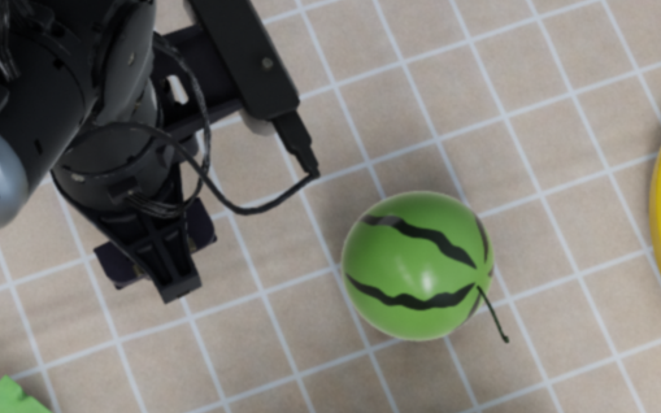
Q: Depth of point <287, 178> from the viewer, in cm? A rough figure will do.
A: 117 centimetres
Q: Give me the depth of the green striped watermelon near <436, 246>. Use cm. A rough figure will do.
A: 108 centimetres
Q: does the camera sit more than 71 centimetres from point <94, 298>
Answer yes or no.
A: Yes
